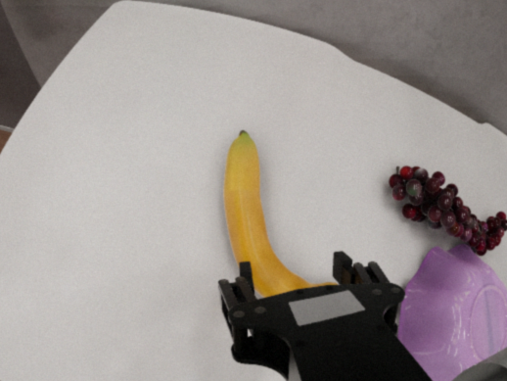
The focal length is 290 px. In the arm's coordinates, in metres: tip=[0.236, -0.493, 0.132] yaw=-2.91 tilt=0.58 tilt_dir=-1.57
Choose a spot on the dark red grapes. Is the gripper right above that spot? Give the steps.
Dark red grapes: at (465, 223)
Where the gripper would land: (274, 278)
Offset right in the picture: about 0.264 m
Offset up in the picture: about 0.029 m
Picture right, in the arm's axes = (cos(yaw), sin(yaw)) = (cos(-2.91), sin(-2.91)) = (-0.973, -0.230)
Picture up, in the arm's axes = (-sin(yaw), cos(yaw)) = (0.230, -0.973)
Move = offset right * picture right + offset up * picture up = 0.264 * (-0.973, -0.230) + 0.029 * (0.230, -0.973) = (-0.250, -0.089) m
New position = tip + move = (0.236, -0.493) + (-0.250, -0.089) = (-0.014, -0.582) m
Length of the move = sqrt((-0.250)^2 + (-0.089)^2) = 0.265 m
Lined up (within 0.02 m)? 0.265 >= 0.02, so no
